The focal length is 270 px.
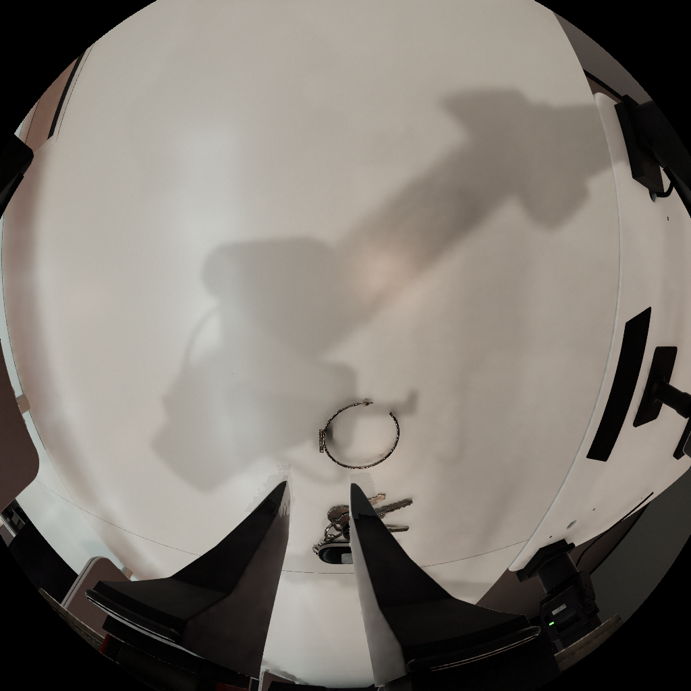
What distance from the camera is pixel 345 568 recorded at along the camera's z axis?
0.236 m

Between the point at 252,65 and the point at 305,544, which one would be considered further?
the point at 305,544

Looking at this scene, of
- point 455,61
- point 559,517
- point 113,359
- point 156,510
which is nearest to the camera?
point 455,61

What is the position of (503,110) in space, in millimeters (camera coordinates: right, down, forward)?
(114, -170, 119)

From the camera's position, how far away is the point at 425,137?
129 mm

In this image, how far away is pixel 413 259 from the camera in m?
0.151

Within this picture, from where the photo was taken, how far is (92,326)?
157mm

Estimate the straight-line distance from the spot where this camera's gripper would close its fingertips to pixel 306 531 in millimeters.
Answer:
169

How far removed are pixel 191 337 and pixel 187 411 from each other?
0.196ft

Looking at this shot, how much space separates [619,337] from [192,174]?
0.388 meters

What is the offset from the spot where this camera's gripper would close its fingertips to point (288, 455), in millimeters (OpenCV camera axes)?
(-32, 23, 92)

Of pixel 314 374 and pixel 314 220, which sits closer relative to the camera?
pixel 314 220

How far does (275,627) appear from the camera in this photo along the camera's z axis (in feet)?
1.059

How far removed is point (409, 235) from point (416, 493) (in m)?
0.199

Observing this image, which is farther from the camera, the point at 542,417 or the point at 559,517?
the point at 559,517

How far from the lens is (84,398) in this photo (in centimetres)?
17.5

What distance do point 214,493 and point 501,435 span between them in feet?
0.832

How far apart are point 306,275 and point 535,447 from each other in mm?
241

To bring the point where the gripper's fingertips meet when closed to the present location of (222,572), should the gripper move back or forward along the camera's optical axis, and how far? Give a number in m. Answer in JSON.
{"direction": "back", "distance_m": 0.050}

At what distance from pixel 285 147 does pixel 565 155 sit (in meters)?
0.212

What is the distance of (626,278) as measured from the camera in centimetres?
15.5

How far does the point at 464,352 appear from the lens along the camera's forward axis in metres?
0.167

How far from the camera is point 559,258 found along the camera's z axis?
0.489 feet

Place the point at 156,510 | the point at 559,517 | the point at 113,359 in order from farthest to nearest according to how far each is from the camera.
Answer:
the point at 559,517 > the point at 156,510 > the point at 113,359

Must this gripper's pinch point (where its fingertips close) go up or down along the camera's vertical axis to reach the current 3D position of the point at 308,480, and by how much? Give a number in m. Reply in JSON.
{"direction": "down", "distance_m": 0.047}

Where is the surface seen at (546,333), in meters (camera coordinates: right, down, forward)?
(0.151, -0.009, 0.164)

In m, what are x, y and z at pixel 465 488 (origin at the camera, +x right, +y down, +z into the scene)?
(0.107, 0.128, 0.202)
